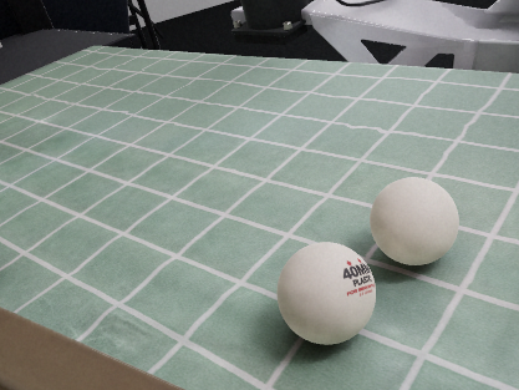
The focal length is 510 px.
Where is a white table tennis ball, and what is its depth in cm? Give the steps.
Location: (406, 233)
Endpoints: (382, 189), (445, 252)
Span in pixels = √((445 − 382)² + (252 − 189)²) = 89 px
True span ≈ 3.9 cm
Depth = focal length × true span ÷ span in pixels = 510 × 3.9 ÷ 89 = 22.3 cm
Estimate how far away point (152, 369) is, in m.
0.215
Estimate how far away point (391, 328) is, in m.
0.211
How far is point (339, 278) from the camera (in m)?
0.192
